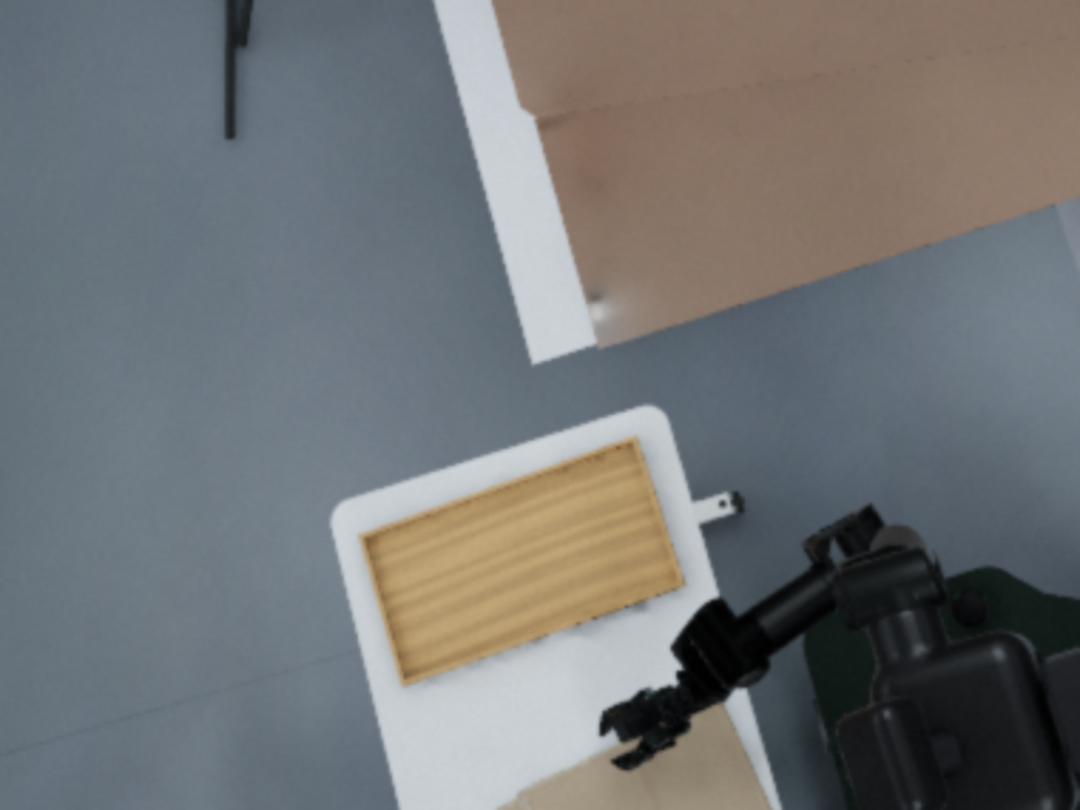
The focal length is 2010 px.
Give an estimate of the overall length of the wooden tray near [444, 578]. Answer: about 1.5 ft
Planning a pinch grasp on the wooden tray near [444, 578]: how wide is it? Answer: about 0.8 ft
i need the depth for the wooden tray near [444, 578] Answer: about 10.9 ft
